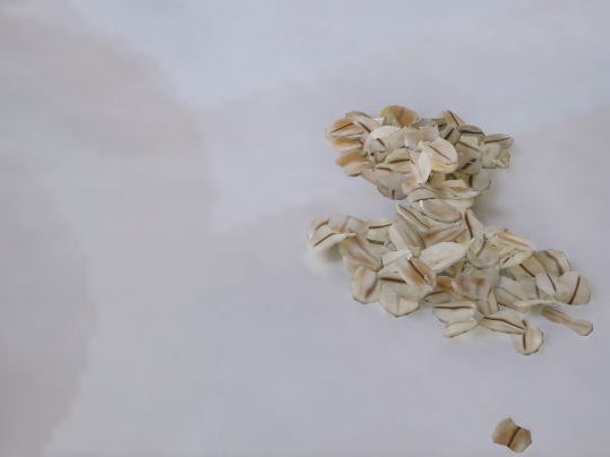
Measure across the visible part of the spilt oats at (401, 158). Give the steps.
True span ≈ 2.4 cm
Opposite edges: (339, 156), (457, 160)
Span in the image = √((457 − 339)² + (160 − 156)²) = 118 px
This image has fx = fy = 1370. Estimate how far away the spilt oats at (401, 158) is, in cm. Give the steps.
Distance = focal length × true span / span in the image = 1370 × 2.4 / 118 = 27.9 cm
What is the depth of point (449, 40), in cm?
31.9
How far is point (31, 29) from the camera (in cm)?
29.5
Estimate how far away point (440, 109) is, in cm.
29.4
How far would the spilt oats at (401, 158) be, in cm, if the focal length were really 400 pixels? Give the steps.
Distance = focal length × true span / span in the image = 400 × 2.4 / 118 = 8.1 cm
